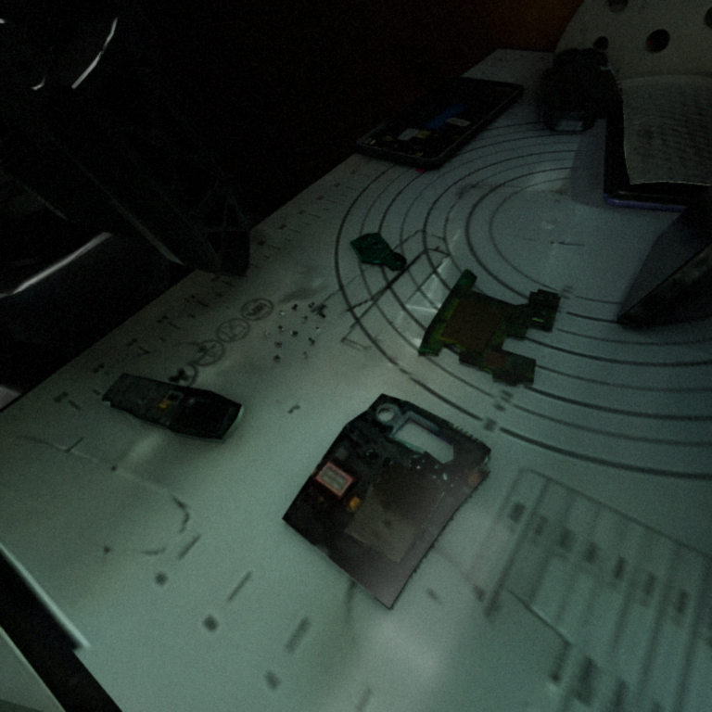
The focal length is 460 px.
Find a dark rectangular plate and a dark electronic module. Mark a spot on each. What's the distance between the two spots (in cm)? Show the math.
Dark rectangular plate: at (359, 513), depth ≈ 16.2 cm
Dark electronic module: at (188, 405), depth ≈ 20.1 cm
Offset across the image ≈ 8.1 cm
Depth offset = 20.1 - 16.2 = 3.9 cm
Distance = sqrt(offset across the image^2 + depth offset^2) = sqrt(8.1^2 + 3.9^2) = 9.0 cm
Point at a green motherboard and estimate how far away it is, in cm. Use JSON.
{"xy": [477, 316], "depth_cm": 22.1}
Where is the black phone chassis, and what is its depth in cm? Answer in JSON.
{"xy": [428, 120], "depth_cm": 38.0}
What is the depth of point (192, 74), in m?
0.813
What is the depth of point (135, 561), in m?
0.162
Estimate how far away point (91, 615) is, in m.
0.151
